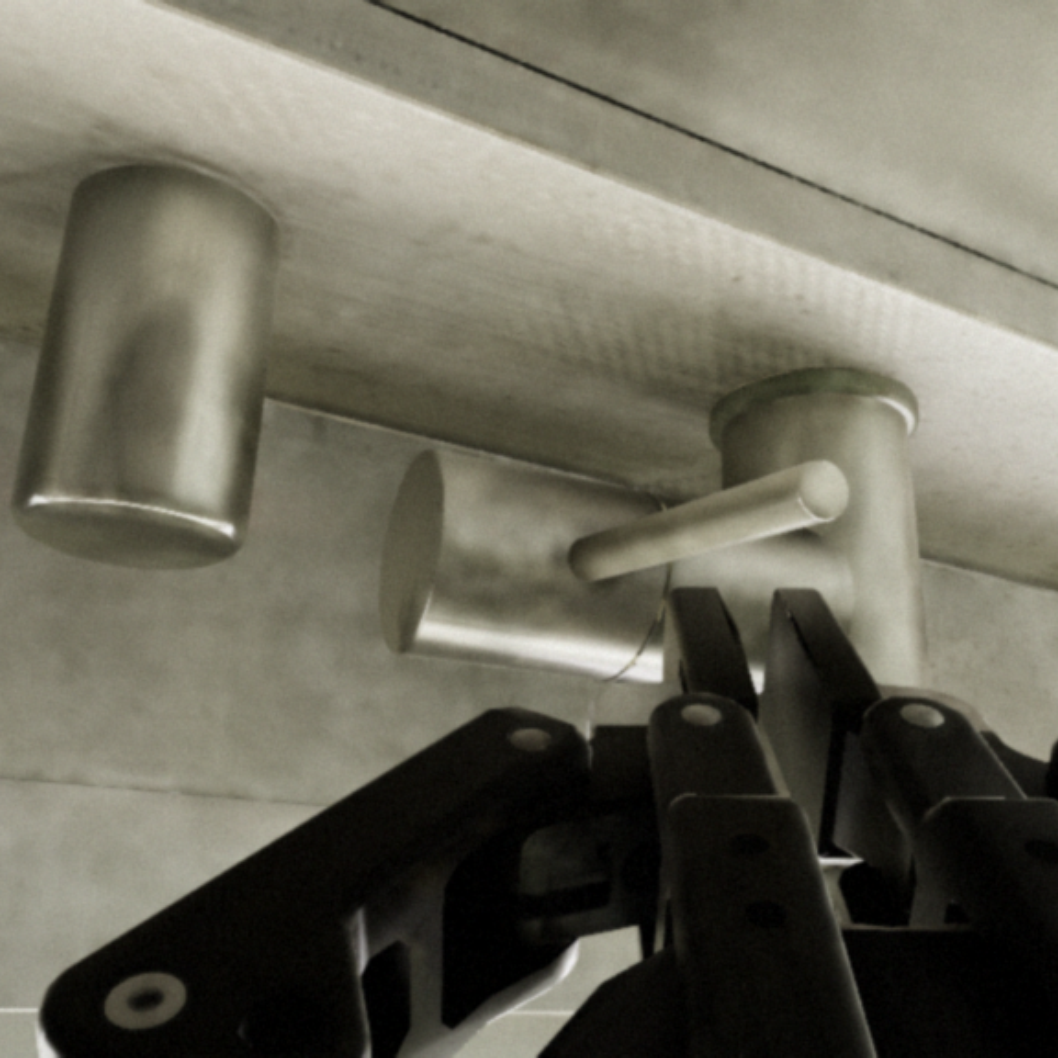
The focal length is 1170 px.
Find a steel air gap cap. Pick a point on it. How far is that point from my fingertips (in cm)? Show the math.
Where the fingertips would meet: pixel (737, 648), depth: about 17.2 cm
Steel air gap cap: pixel (206, 285), depth: about 21.6 cm
Forward = object depth - fingertip depth = 21.6 - 17.2 = 4.4 cm
Right of the fingertips: about -9.1 cm
Down from the fingertips: about -6.2 cm
Straight-line distance = sqrt(forward^2 + right^2 + down^2) = sqrt(4.4^2 + (-9.1)^2 + (-6.2)^2) = 11.9 cm
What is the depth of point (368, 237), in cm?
24.0
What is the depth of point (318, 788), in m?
0.29
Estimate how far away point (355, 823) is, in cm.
10.3
